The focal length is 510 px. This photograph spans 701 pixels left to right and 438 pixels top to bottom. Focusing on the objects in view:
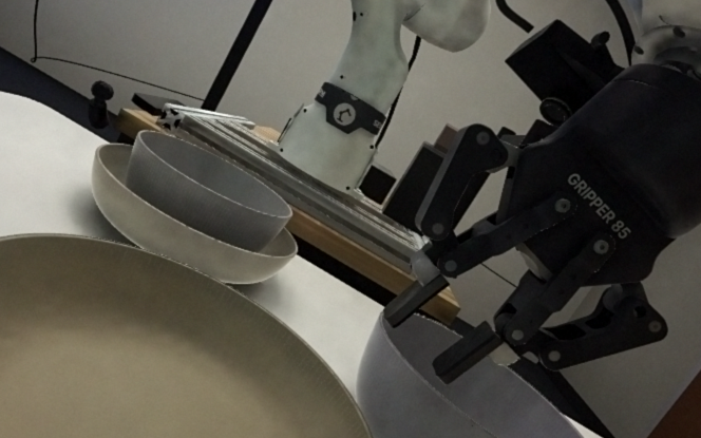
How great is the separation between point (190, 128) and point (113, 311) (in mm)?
525

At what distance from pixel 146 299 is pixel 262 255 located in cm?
13.3

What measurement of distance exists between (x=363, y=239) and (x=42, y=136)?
1.501 feet

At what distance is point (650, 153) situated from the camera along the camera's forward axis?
0.226 meters

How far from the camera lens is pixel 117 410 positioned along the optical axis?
0.807 feet

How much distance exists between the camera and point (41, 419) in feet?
0.704

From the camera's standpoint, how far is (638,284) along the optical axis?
26.3 centimetres

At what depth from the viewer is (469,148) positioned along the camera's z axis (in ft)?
0.816

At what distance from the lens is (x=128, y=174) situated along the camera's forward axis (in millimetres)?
450

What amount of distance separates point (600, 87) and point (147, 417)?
308 mm

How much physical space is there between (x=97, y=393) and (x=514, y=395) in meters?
0.325

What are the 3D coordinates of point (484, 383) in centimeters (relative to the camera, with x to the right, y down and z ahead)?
(10.9, 13.9, 44.8)

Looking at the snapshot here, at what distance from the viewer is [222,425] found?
282 millimetres

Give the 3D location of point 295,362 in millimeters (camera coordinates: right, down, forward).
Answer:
(-37, 91, 325)

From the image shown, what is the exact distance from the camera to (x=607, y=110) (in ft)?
0.792

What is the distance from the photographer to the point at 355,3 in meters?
0.790

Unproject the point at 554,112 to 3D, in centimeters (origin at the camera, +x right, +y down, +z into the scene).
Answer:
(12.3, -6.6, 32.9)
